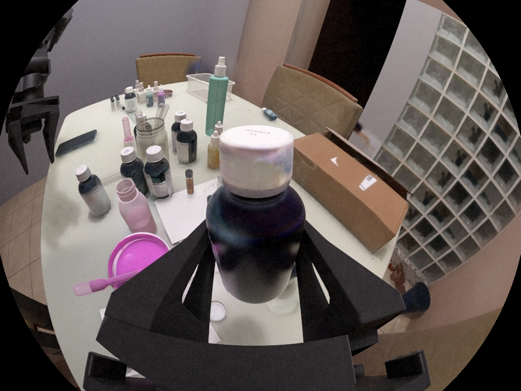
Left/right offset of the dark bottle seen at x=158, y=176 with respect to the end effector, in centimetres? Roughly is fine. It comes to 17 centimetres left.
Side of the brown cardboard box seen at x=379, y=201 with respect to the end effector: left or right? From what I can see, right.
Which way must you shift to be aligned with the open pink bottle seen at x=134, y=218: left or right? Left, judging by the image.
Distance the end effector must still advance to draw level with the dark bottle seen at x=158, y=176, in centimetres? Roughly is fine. It's 17 centimetres.
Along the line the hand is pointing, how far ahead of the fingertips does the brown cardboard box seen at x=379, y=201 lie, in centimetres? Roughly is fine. 17 centimetres more.
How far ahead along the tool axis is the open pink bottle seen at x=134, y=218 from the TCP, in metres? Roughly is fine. Approximately 0.07 metres.
